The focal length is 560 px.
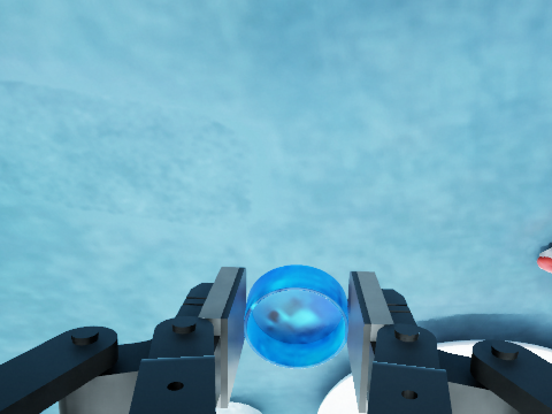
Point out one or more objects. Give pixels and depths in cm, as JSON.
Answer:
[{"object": "blue bottle cap", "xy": [313, 326], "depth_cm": 16.9}]

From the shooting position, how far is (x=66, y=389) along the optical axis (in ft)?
0.33

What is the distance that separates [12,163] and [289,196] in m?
0.13

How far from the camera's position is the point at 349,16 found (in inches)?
8.43

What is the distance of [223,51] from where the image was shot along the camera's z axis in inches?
8.95

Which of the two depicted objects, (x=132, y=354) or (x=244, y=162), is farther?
(x=244, y=162)

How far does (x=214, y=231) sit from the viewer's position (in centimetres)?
29.9

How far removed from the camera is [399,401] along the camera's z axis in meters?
0.08

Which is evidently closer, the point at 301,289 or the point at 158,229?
the point at 301,289

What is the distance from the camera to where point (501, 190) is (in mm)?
268

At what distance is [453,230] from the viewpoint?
288mm

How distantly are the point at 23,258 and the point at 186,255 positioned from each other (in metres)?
0.09

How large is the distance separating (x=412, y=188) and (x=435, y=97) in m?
0.05

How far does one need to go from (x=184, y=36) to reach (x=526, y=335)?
10.77 inches

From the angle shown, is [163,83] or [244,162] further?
[244,162]

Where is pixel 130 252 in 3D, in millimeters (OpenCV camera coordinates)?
(-80, 25, 314)

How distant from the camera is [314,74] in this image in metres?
0.23

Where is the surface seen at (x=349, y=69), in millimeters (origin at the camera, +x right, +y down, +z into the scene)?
(30, -57, 229)
